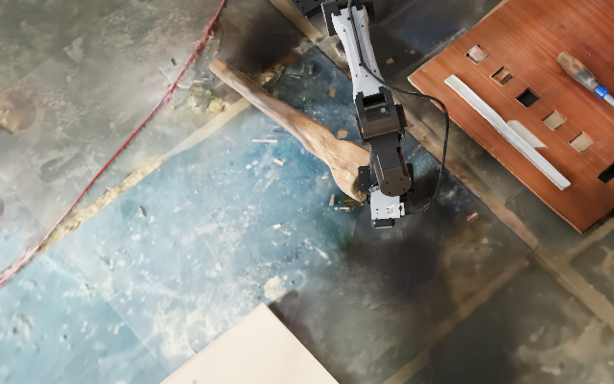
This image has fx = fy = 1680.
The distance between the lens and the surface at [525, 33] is 10.9 feet.
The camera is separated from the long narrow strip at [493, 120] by 10.6 feet.
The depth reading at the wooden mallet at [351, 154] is 10.5 feet.
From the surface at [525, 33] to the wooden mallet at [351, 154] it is 1.5 feet.
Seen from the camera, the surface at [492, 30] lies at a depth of 10.9 feet.
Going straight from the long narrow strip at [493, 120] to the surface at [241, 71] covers 1.8 feet.
